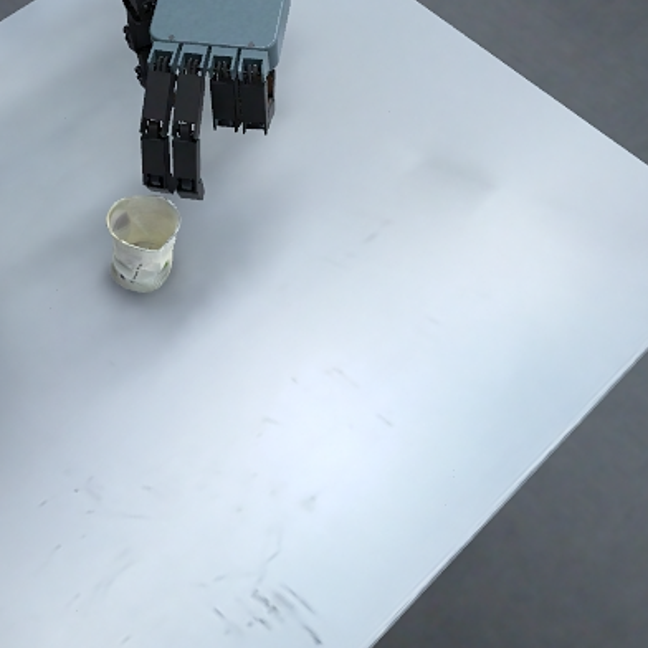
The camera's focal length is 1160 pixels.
Q1. Please estimate how far the white cup at [149, 243] lies from the point at [595, 425].
A. 0.55 meters
B. 1.05 meters
A1. B. 1.05 meters

Q2. Can you measure the point at [60, 252] to the point at [538, 23]?
A. 0.83 meters
B. 1.57 meters
C. 2.99 meters
A2. B. 1.57 meters

Q3. Need depth of the point at [595, 425] from the camera.
A. 3.36 meters
B. 1.95 meters
C. 0.66 meters
D. 1.13 meters
A3. B. 1.95 meters

